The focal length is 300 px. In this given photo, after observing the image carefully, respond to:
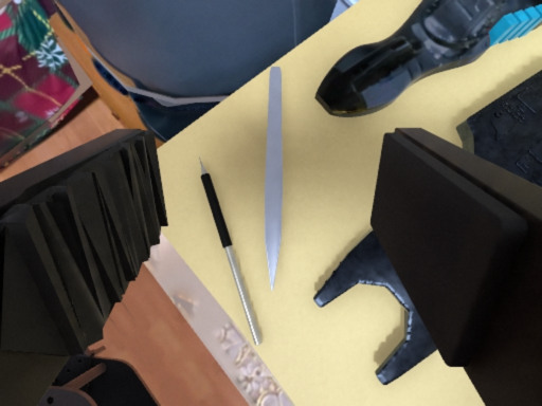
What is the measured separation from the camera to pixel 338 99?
0.202m

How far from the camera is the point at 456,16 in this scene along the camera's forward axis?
0.200 meters

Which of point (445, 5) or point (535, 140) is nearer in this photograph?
point (535, 140)

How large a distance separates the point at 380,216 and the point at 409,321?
0.121 m

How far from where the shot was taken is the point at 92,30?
352mm

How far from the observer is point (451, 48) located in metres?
0.201

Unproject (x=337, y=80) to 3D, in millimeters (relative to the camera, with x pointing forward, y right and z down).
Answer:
(201, 44, -81)

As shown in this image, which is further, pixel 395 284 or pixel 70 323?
pixel 395 284

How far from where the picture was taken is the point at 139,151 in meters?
0.072

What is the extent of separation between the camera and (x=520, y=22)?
185 mm

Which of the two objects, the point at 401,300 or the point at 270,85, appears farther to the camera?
the point at 270,85

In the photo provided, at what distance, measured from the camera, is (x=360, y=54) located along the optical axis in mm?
196

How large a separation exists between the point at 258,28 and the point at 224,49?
44 mm

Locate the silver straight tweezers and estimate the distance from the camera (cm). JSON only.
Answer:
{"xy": [274, 85], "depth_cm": 21.3}

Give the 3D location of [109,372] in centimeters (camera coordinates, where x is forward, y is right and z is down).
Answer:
(67.6, -35.9, 37.8)

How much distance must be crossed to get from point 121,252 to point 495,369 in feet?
0.217

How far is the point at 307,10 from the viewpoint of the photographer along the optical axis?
0.351 meters

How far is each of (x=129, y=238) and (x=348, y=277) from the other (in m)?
0.139
